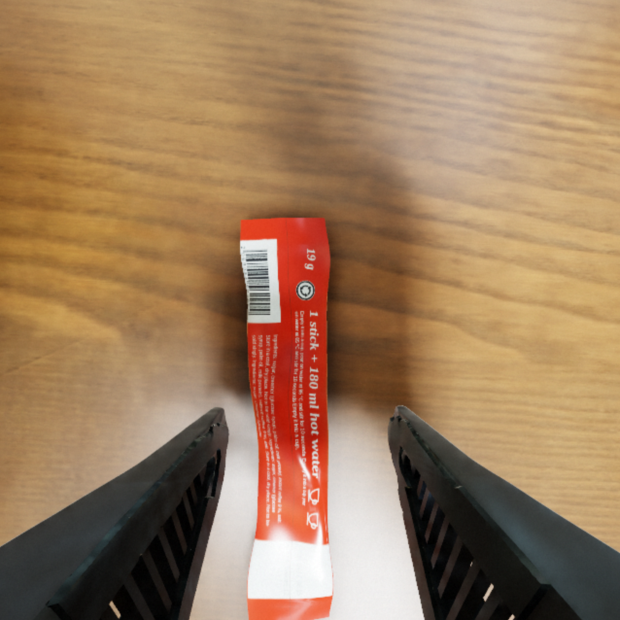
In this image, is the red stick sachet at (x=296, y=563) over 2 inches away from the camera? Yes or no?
yes
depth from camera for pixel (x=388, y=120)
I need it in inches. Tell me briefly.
The range from the camera to pixel (x=388, y=120) is 4.8 inches.
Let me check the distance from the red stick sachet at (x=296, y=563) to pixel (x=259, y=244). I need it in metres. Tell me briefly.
Taking depth into account, the red stick sachet at (x=296, y=563) and pixel (x=259, y=244) are 0.120 metres apart.
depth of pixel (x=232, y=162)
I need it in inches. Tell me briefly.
The range from the camera to pixel (x=232, y=162) is 4.8 inches.
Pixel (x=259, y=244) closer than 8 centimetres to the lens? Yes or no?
no
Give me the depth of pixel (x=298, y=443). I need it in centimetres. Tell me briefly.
The range from the camera to pixel (x=298, y=443) is 10.1 centimetres.
